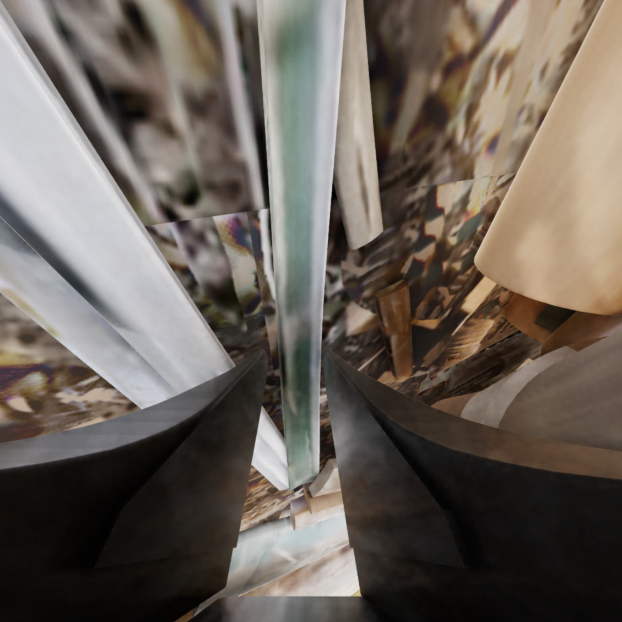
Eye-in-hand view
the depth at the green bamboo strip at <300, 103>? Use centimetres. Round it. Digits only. 6
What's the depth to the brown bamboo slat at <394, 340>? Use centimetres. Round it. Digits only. 19
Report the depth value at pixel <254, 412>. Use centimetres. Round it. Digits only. 9
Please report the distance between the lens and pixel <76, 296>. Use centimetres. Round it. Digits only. 7
